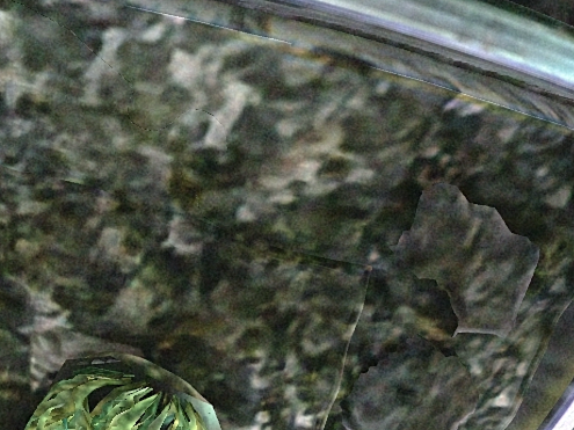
Question: What distance separates the light green seaweed handful at (100, 405) from the camera?
1. 9.5 in
2. 32.2 in
3. 17.4 in
4. 5.1 in
Answer: 4. 5.1 in

Question: which of the seaweed scrap at (434, 377) and point (344, 46) does the camera see from farther away
1. point (344, 46)
2. the seaweed scrap at (434, 377)
Answer: 2. the seaweed scrap at (434, 377)

Question: Determine the distance from point (106, 12) to the light green seaweed handful at (100, 405).
1. 4.0 in
2. 5.6 in
Answer: 1. 4.0 in

Question: please estimate depth for point (465, 263)
1. 20.6 in
2. 5.5 in
3. 10.7 in
Answer: 2. 5.5 in

Question: How far away from the viewer does point (106, 12) sit?
1. 4.6 in
2. 2.4 in
3. 1.2 in
Answer: 1. 4.6 in

